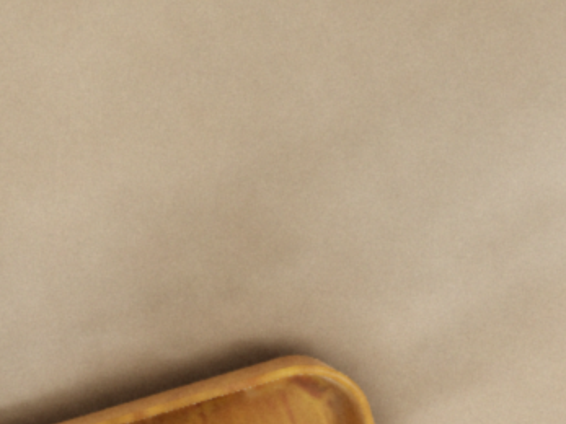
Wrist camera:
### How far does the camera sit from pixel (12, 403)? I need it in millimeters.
164 millimeters

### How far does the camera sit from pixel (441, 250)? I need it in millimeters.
175 millimeters

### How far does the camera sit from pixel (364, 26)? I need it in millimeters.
156 millimeters

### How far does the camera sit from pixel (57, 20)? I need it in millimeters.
141 millimeters

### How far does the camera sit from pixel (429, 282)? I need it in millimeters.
177 millimeters

